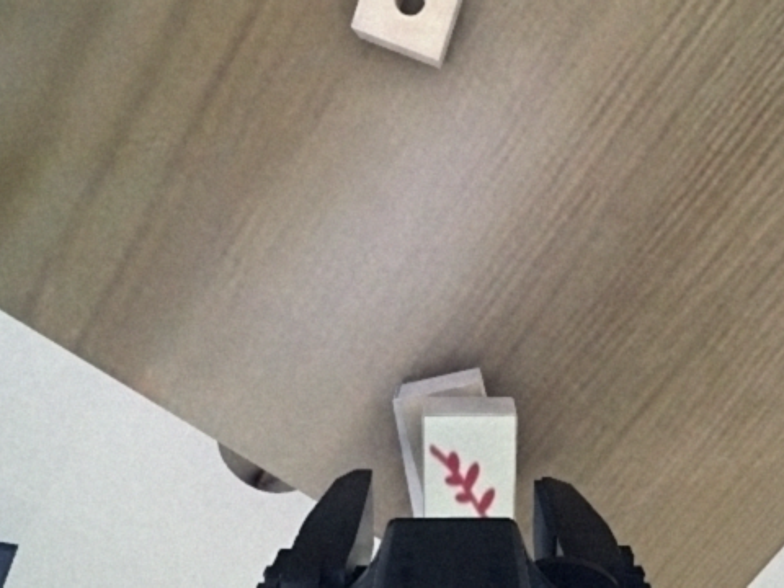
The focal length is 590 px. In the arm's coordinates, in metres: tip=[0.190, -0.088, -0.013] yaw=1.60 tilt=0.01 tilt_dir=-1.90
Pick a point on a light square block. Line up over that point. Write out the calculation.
Light square block: at (402, 36)
Going straight down, the gripper lands at: (454, 486)
Gap right in the image ≈ -0.017 m
Gap up in the image ≈ 0.150 m
Image right, in the arm's axes = (cos(yaw), sin(yaw)) = (cos(1.60), sin(1.60)) = (-0.029, 1.000)
Image up, in the arm's axes = (-sin(yaw), cos(yaw)) = (-1.000, -0.029)
Move = gap right × image right + gap up × image up = -0.017 × (-0.029, 1.000) + 0.150 × (-1.000, -0.029) = (-0.150, -0.021) m
Goal = tip + move = (0.190, -0.088) + (-0.150, -0.021) = (0.040, -0.109) m
Length of the move = √((-0.150)² + (-0.021)²) = 0.151 m
Already lined up (within 0.02 m)? 0.151 ≥ 0.02, so no
